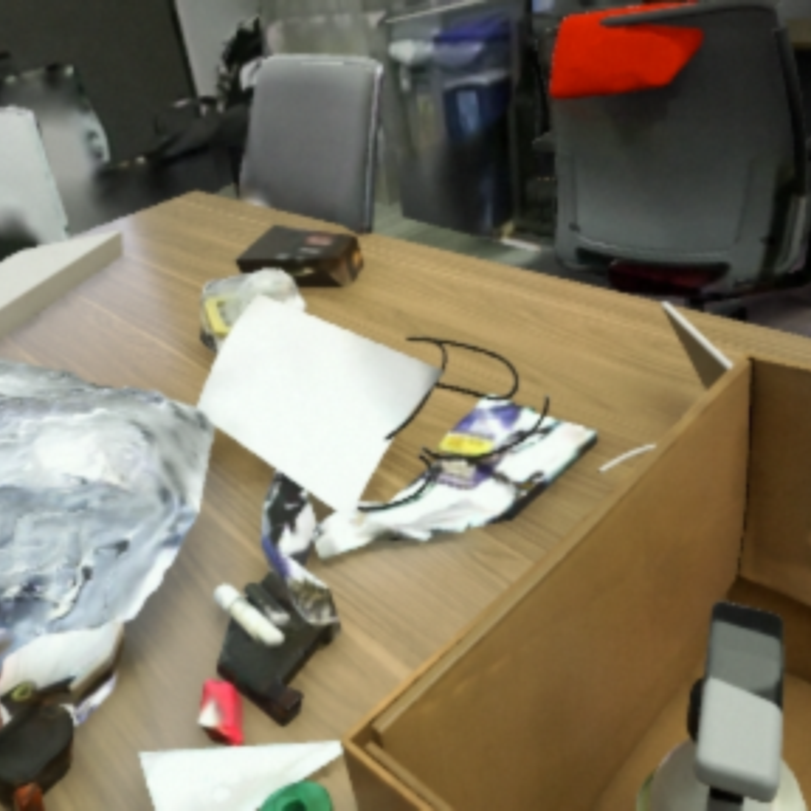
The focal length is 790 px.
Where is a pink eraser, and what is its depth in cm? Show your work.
Pixel: (226, 705)
Opposite edges: (219, 681), (219, 742)
Span in pixels = 742 − 681 = 61 px
True span ≈ 4.7 cm
Depth = focal length × true span / span in pixels = 790 × 4.7 / 61 = 60.9 cm
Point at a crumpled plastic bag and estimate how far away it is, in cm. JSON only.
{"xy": [46, 466], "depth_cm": 61.0}
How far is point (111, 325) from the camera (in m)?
1.42
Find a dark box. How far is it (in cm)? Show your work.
Pixel: (297, 254)
Opposite edges: (245, 250), (362, 265)
Span in pixels = √((362 − 245)² + (265 − 250)²) = 118 px
True span ≈ 21.3 cm
Depth = focal length × true span / span in pixels = 790 × 21.3 / 118 = 142.6 cm
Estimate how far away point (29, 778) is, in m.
0.60
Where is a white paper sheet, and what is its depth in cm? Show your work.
Pixel: (302, 426)
Opposite edges: (265, 461), (350, 332)
Span in pixels = √((350 − 265)² + (461 − 332)²) = 154 px
True span ≈ 17.3 cm
Depth = focal length × true span / span in pixels = 790 × 17.3 / 154 = 88.7 cm
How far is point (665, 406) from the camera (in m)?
0.91
